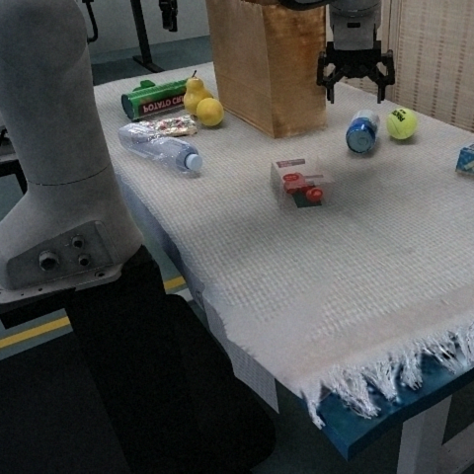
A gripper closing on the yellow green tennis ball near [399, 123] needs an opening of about 6.6 centimetres.
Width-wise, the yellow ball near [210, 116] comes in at 6.4 centimetres.
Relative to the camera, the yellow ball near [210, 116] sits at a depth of 117.5 centimetres.
